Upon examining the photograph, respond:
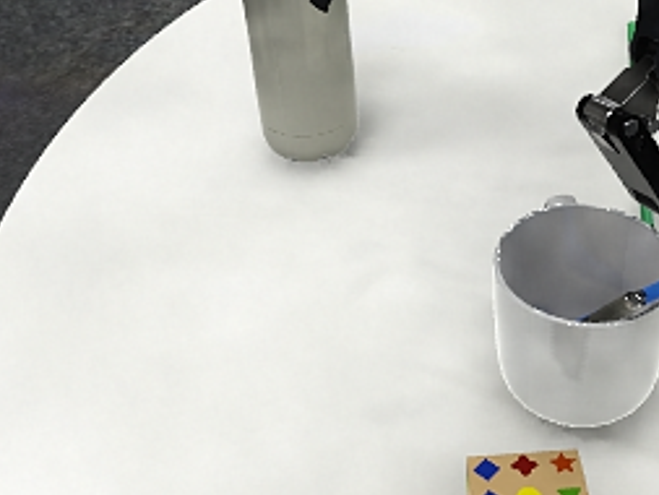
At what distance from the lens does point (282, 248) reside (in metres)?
0.775

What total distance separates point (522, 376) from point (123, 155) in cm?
38.5

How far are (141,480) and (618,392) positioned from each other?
255 mm

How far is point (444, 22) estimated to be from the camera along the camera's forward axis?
0.972m

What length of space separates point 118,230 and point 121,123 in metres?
0.129

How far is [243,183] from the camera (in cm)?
83.2

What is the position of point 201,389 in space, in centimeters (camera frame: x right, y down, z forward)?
(-7.3, 8.1, 68.9)

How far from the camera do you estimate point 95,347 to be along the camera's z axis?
0.723 metres

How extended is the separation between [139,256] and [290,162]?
0.435 ft

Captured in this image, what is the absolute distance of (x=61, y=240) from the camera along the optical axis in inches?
31.62

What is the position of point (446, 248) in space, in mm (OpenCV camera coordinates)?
(75, 1, 760)

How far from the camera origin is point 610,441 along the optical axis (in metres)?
0.632

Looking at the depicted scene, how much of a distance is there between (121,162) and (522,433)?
375 millimetres

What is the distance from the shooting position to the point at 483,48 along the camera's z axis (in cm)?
93.6

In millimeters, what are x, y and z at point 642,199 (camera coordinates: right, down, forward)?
(120, -19, 455)

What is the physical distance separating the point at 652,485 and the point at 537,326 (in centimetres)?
10.9

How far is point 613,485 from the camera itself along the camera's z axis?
2.005 ft

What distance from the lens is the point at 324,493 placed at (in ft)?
2.052

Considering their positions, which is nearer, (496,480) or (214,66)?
(496,480)
